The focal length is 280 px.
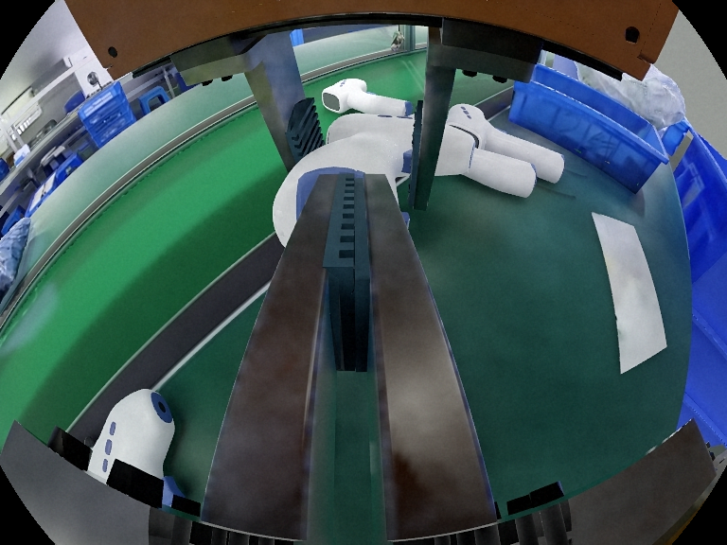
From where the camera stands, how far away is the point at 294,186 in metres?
0.072

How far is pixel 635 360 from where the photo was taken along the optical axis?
0.145m

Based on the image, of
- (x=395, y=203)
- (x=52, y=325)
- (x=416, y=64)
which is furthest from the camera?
(x=416, y=64)

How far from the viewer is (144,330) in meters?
0.201

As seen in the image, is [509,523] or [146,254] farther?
[146,254]

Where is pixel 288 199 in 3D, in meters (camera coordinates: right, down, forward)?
(-0.021, -0.020, 0.075)

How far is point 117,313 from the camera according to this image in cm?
21.1

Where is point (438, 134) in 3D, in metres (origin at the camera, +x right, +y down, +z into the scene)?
(0.024, -0.044, 0.081)

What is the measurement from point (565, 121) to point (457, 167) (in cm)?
27.7

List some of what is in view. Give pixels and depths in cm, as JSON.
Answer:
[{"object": "white thermometer", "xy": [394, 107], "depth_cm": 32.7}, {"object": "white paper sheet", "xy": [633, 294], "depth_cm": 17.6}, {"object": "blue battery bin", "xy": [574, 117], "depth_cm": 26.0}]

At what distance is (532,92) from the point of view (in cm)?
27.7

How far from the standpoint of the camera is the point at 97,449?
0.324 ft

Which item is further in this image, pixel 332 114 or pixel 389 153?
pixel 332 114

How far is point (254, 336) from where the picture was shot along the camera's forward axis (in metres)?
0.027

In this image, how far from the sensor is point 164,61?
0.189 ft

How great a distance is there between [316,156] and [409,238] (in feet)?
0.185

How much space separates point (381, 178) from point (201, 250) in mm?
245

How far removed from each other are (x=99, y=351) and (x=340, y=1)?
327 mm
